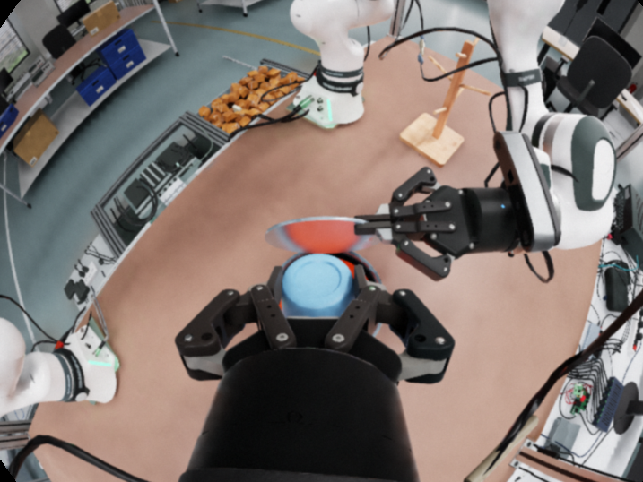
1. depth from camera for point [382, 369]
About 10.4 centimeters from the camera.
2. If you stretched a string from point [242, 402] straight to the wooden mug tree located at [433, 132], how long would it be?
Estimated: 81.3 centimeters.
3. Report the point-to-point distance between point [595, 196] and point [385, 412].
Close to 32.7 centimeters.
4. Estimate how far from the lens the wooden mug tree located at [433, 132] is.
I'd estimate 70.2 centimeters.
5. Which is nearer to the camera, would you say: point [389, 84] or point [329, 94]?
The closer one is point [329, 94].
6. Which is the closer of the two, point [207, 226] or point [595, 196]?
Point [595, 196], by the look of it.
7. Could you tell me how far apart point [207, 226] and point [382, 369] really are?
My estimate is 63.9 centimeters.
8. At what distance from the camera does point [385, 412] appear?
6.6 centimeters from the camera.
